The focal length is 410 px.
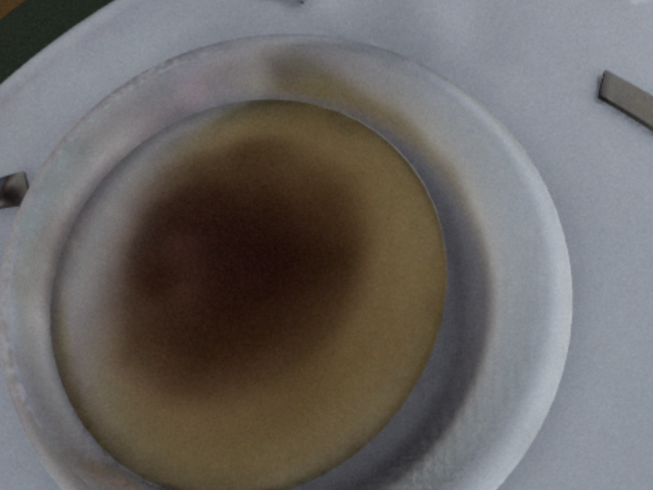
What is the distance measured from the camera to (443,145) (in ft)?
0.29

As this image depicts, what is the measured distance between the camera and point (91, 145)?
9.6 cm

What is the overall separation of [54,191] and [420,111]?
9.4cm

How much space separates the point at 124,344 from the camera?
82 mm

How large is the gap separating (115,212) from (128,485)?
6.5 centimetres

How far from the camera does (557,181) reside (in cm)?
10.2

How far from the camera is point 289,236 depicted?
0.09m

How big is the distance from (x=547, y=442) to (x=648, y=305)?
0.154 feet

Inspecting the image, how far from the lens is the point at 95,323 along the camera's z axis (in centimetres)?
8.4

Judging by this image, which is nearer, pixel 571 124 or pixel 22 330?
pixel 22 330

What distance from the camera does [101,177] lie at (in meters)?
0.10

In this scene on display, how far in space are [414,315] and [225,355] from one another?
39 mm

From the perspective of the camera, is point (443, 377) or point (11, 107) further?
point (11, 107)

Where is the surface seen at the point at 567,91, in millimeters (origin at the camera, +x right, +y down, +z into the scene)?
(82, -55, 117)

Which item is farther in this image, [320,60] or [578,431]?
[320,60]

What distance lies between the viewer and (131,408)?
0.241ft

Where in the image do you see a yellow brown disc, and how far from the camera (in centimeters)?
(225, 242), 9.3 centimeters

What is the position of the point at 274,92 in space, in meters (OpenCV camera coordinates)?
(-0.015, -0.042, 0.106)
